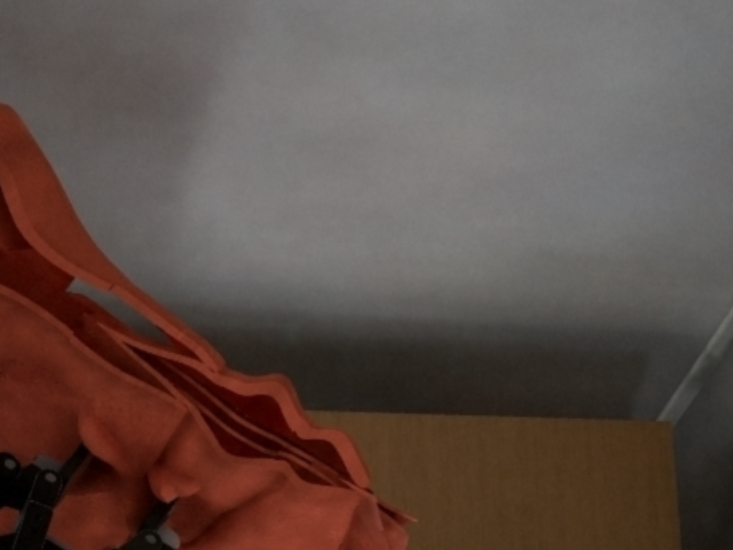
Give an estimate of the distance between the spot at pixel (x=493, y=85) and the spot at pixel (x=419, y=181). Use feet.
~0.4 ft
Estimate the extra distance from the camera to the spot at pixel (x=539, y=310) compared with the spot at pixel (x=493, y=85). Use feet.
~1.0 ft
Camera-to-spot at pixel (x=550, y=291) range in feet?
~5.7 ft
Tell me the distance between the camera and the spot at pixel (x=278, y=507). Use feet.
~3.9 ft
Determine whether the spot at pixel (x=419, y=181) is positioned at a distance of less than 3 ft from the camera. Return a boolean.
False
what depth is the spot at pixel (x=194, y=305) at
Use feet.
~5.8 ft
